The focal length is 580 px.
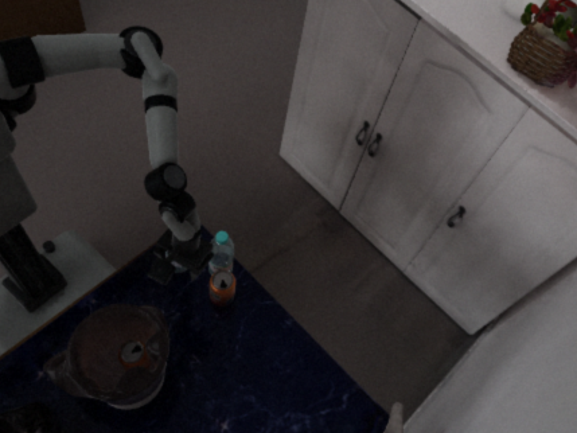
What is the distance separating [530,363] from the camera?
4.361 feet

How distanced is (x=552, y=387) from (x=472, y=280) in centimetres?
119.5

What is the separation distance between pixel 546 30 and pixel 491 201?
587 mm

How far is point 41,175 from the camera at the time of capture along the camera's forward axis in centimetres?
257.2

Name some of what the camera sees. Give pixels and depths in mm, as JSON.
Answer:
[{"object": "woven basket", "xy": [550, 54], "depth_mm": 1452}, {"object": "white cabinet", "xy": [475, 273], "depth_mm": 2172}, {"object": "orange can", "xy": [221, 296], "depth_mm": 1506}]

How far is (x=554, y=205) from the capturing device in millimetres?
1680

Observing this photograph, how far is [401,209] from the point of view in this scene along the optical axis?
7.484ft

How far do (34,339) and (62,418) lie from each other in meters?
0.21

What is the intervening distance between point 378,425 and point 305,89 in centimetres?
131.5

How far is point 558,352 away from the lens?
1192 millimetres

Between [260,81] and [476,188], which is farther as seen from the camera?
[260,81]

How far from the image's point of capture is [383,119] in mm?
2031

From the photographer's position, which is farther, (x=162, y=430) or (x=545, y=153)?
(x=545, y=153)

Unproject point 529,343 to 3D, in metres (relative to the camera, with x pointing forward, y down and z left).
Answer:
(1.523, 0.338, -0.641)

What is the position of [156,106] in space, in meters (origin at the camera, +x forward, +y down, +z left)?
(1.164, -0.215, 0.257)

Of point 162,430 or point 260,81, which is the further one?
point 260,81

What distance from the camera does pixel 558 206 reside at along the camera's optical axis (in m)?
1.67

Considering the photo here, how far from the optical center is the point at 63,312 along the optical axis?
1.53 metres
